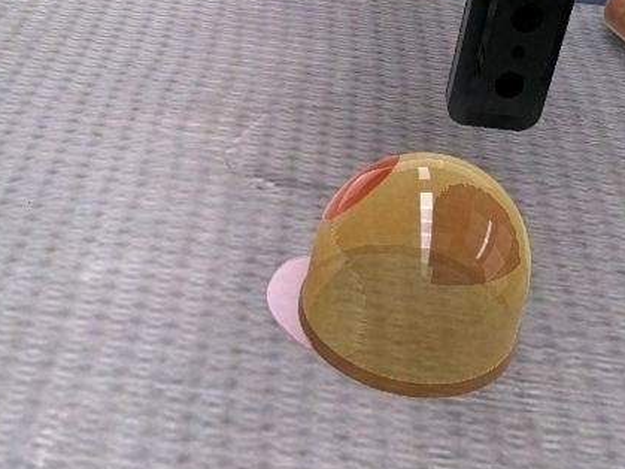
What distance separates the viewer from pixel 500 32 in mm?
226

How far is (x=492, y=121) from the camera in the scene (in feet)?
0.810

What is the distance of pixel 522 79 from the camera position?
23.4 cm

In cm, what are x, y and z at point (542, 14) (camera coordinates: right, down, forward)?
(4.9, -4.7, 22.4)

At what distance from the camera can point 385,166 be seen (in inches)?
12.53

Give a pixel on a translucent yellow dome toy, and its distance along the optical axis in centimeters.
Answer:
[431,315], 30.2 centimeters

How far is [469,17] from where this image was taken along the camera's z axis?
23.2 centimetres

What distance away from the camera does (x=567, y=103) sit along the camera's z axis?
1.625 feet

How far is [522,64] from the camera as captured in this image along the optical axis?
0.757 feet

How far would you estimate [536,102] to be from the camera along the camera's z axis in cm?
23.6
